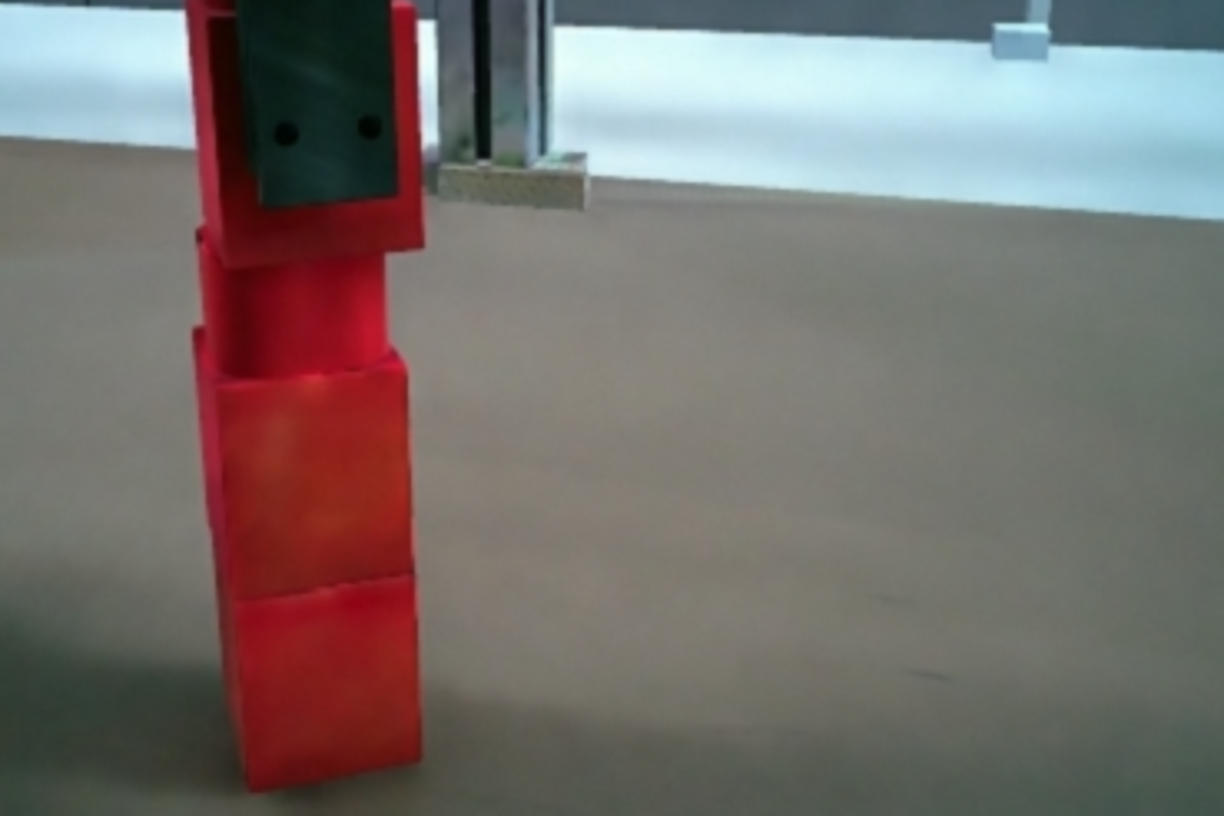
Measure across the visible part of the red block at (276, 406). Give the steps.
True size ≈ 3.7 cm
Endpoints: (199, 413), (407, 396)
Size in pixels = √((407 - 199)² + (413 - 396)²) = 209 px
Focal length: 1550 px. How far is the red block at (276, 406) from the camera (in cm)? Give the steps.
Distance from the camera = focal length × true size / size in pixels = 1550 × 3.7 / 209 = 27.4 cm
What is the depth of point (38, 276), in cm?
55.3
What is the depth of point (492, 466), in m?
0.401
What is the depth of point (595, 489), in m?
0.387
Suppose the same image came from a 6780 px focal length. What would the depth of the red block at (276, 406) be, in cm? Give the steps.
Distance from the camera = focal length × true size / size in pixels = 6780 × 3.7 / 209 = 120.0 cm
